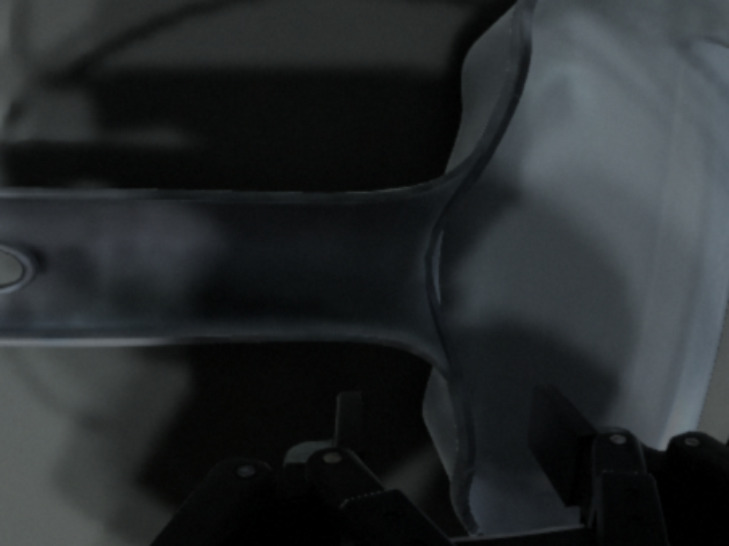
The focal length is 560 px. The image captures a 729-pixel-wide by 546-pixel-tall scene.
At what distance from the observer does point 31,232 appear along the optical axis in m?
0.090

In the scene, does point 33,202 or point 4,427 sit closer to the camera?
point 33,202

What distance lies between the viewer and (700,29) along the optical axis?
0.674 feet

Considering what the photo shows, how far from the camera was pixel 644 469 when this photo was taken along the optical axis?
0.105 meters

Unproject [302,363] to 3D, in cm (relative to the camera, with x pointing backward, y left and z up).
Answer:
(-18.3, 2.1, -3.0)

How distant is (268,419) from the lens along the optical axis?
7.17 inches

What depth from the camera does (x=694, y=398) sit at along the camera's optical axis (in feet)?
0.814

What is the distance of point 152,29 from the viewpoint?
0.477 ft

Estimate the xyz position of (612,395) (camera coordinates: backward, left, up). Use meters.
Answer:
(-0.236, -0.115, -0.057)

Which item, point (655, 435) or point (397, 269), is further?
point (655, 435)

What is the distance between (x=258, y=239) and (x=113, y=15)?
0.090 meters

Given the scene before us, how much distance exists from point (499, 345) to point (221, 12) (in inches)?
6.00

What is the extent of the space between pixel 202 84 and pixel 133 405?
0.336ft

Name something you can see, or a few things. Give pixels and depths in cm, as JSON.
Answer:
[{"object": "white dustpan", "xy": [616, 165], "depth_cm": 21.2}]

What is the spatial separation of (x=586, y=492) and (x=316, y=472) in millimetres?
67

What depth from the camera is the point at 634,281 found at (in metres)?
0.227

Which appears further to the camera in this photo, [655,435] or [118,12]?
[655,435]

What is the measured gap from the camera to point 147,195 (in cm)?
9.3
